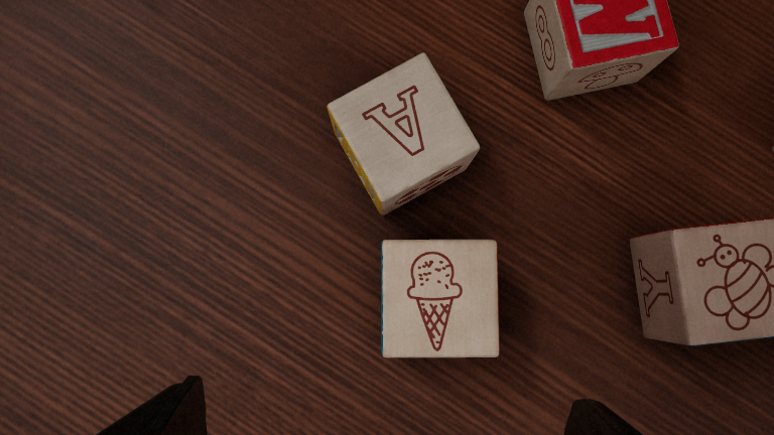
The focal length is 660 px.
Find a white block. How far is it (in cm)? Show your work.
Pixel: (461, 292)
Opposite edges: (380, 298), (498, 298)
Size in pixels = 498 - 380 = 118 px
True size ≈ 3.0 cm
Distance = focal length × true size / size in pixels = 660 × 3.0 / 118 = 16.8 cm
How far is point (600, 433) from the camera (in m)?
0.082
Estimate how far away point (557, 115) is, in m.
0.204
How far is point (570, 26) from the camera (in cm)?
17.6
